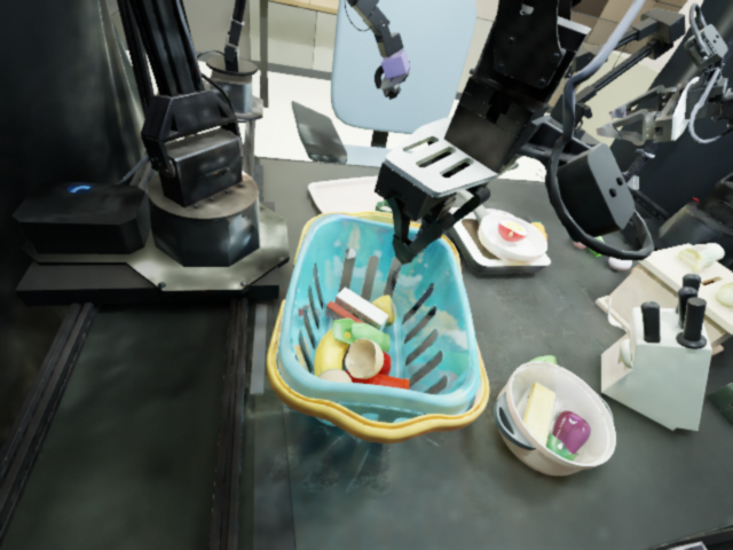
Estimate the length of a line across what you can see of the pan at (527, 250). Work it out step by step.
Physical size ≈ 11.8 cm
Edge pixels: (478, 226), (544, 252)
Apparent size = sqrt((544 - 478)^2 + (252 - 226)^2) = 71 px
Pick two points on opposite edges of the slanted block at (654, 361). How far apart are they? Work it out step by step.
Physical size ≈ 14.2 cm
Edge pixels: (645, 415), (664, 308)
Apparent size = sqrt((664 - 645)^2 + (415 - 308)^2) = 109 px
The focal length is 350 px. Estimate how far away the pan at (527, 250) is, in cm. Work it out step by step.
Depth = focal length * physical size / apparent size = 350 * 11.8 / 71 = 58.2 cm
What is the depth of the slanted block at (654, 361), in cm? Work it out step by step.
Depth = focal length * physical size / apparent size = 350 * 14.2 / 109 = 45.6 cm
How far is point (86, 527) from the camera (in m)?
0.281
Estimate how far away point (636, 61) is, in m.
0.950
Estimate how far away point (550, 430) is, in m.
0.391
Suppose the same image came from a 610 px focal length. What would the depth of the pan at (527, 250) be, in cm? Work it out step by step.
Depth = focal length * physical size / apparent size = 610 * 11.8 / 71 = 101.4 cm
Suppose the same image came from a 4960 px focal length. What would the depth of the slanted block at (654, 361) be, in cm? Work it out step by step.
Depth = focal length * physical size / apparent size = 4960 * 14.2 / 109 = 646.2 cm
